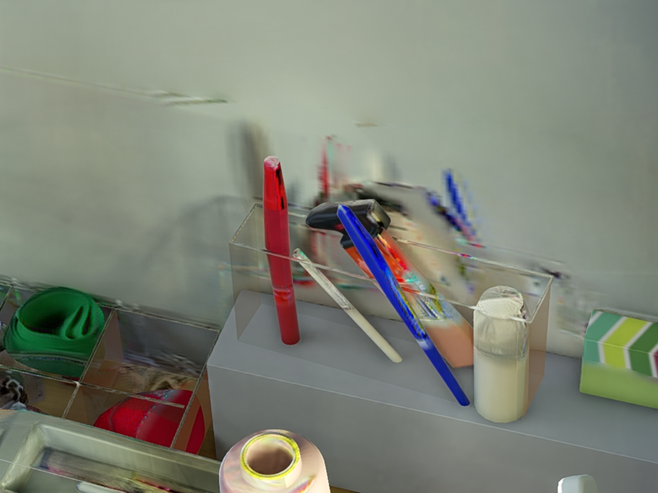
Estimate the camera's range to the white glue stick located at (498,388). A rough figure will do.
121 cm

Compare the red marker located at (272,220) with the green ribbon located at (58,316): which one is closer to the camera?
the red marker

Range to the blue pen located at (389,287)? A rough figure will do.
118 cm

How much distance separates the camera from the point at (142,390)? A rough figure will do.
138 cm

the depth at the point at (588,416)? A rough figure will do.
123 cm

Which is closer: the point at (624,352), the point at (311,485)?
the point at (311,485)

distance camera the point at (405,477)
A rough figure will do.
129 cm

